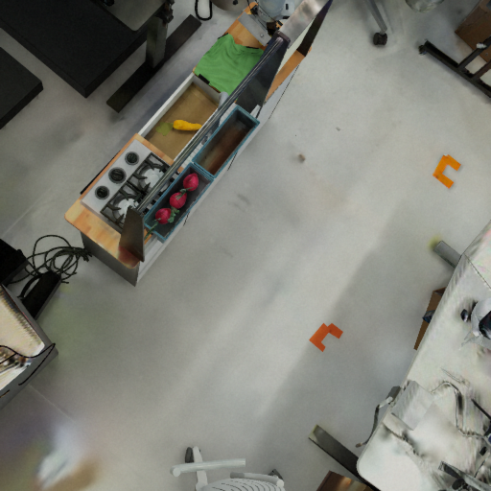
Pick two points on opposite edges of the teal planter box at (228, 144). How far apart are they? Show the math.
Actual size ≈ 10.0 cm
Endpoints: (214, 132), (237, 151)
Size in the image = √((237 − 214)² + (151 − 132)²) = 30 px
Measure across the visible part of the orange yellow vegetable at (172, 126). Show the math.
Actual size ≈ 16.4 cm
Endpoints: (155, 129), (199, 124)
Size in the image = √((199 − 155)² + (129 − 124)²) = 44 px
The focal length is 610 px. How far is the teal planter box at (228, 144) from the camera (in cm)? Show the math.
Distance from the camera = focal length × actual size ÷ size in the image = 610 × 10.0 ÷ 30 = 203.3 cm
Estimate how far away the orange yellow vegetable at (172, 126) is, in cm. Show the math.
Distance from the camera = focal length × actual size ÷ size in the image = 610 × 16.4 ÷ 44 = 227.4 cm
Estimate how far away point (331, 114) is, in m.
2.978
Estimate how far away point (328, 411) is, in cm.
264.9
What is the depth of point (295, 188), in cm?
285.3
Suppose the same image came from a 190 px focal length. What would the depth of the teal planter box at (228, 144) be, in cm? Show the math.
Distance from the camera = focal length × actual size ÷ size in the image = 190 × 10.0 ÷ 30 = 63.3 cm
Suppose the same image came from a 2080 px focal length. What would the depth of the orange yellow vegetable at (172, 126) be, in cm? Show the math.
Distance from the camera = focal length × actual size ÷ size in the image = 2080 × 16.4 ÷ 44 = 775.3 cm
